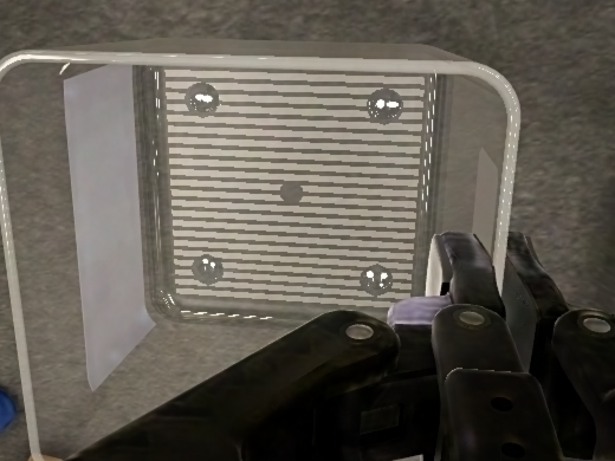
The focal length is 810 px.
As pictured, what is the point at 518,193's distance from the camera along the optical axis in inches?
10.72

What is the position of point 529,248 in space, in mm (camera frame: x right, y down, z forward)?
(45, 4, 165)

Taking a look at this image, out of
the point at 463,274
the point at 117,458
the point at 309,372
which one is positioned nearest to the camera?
the point at 117,458

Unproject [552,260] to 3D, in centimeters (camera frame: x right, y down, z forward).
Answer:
(8.3, 1.0, 27.9)

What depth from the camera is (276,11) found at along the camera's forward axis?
258 mm

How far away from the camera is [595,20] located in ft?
0.822

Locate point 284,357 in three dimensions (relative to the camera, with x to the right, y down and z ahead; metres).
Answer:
(-0.003, 0.018, 0.116)

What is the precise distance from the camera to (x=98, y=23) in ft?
0.867

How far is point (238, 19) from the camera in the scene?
26.0cm

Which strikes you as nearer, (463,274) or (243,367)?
(243,367)

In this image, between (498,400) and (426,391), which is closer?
(498,400)

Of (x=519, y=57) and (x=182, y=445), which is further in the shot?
(x=519, y=57)

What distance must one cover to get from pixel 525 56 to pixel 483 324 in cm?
15.1

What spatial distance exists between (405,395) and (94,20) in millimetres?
188

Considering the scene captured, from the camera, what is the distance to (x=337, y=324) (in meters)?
0.126

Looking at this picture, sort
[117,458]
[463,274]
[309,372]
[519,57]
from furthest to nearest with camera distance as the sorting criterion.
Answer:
[519,57] → [463,274] → [309,372] → [117,458]

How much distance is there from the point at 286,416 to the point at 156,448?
0.064 feet

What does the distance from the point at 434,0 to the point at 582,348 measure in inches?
6.20

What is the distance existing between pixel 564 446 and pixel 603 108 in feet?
0.509

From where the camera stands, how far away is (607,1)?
0.818ft

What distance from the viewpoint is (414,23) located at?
25.5 centimetres

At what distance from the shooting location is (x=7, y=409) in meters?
0.317
